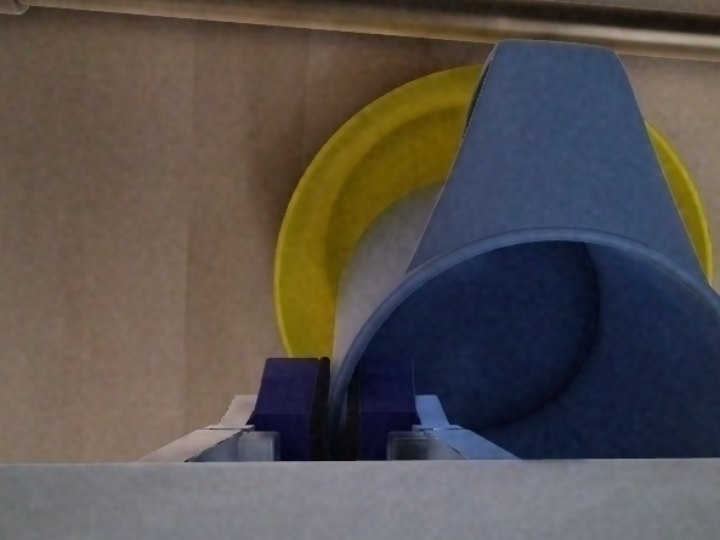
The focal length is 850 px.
From where this photo was taken, how far away is the spot at (302, 522) in mm?
Approximately 90 millimetres.
From where this photo was taken, how far away is the spot at (379, 410) in mm?
Approximately 142 millimetres.
From where this photo was taken, how far away is the spot at (463, 314) in mm?
Approximately 245 millimetres.
